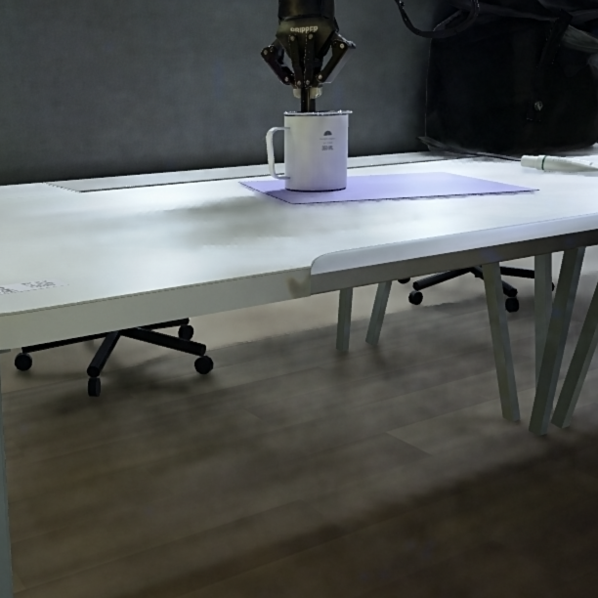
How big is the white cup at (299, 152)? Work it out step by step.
Real size ≈ 10.7 cm
Endpoints: (267, 152), (347, 152)
Apparent size = 347 − 267 = 80 px
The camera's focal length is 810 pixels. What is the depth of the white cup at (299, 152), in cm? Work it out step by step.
Distance from the camera = focal length × real size ÷ apparent size = 810 × 10.7 ÷ 80 = 108.3 cm
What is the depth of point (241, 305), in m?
0.619
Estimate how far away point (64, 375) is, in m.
2.551
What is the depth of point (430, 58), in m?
1.595
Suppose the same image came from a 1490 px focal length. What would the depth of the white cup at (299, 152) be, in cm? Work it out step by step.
Distance from the camera = focal length × real size ÷ apparent size = 1490 × 10.7 ÷ 80 = 199.3 cm
